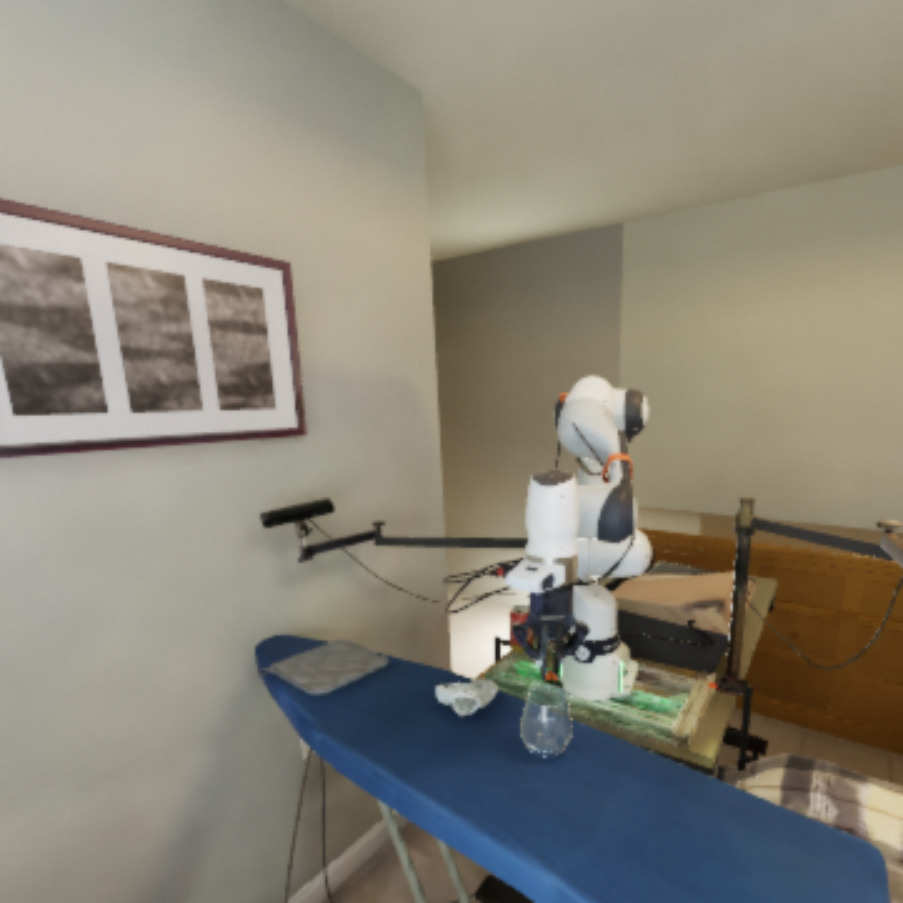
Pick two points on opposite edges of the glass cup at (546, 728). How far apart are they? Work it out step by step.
True span ≈ 12.1 cm
Edge pixels: (546, 686), (546, 757)
Apparent span = 757 - 686 = 71 px
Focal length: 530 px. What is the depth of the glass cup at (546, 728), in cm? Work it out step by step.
Depth = focal length × true span / apparent span = 530 × 12.1 / 71 = 90.3 cm
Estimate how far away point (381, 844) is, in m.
1.855
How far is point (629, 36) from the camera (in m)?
1.414
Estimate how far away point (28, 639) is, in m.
1.001
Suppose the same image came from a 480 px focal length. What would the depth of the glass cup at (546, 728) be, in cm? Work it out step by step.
Depth = focal length × true span / apparent span = 480 × 12.1 / 71 = 81.8 cm
